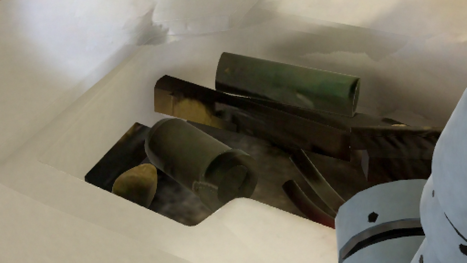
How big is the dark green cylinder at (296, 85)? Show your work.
Actual size ≈ 12.8 cm
Opposite edges: (216, 70), (358, 97)
Size in the image = √((358 − 216)² + (97 − 70)²) = 145 px
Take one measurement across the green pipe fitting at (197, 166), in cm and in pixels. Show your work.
Actual size ≈ 4.8 cm
Opposite edges: (184, 187), (216, 139)
Size in the image = √((216 − 184)² + (187 − 139)²) = 58 px
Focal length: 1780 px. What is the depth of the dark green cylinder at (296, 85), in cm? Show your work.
Depth = focal length × actual size / size in the image = 1780 × 12.8 / 145 = 157.1 cm
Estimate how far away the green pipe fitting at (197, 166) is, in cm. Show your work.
Depth = focal length × actual size / size in the image = 1780 × 4.8 / 58 = 147.3 cm
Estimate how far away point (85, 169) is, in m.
1.511
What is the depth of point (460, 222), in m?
0.638
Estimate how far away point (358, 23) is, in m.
1.576
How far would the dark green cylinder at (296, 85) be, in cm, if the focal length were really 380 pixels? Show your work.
Depth = focal length × actual size / size in the image = 380 × 12.8 / 145 = 33.5 cm
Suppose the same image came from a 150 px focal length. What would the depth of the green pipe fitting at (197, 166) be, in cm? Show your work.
Depth = focal length × actual size / size in the image = 150 × 4.8 / 58 = 12.4 cm
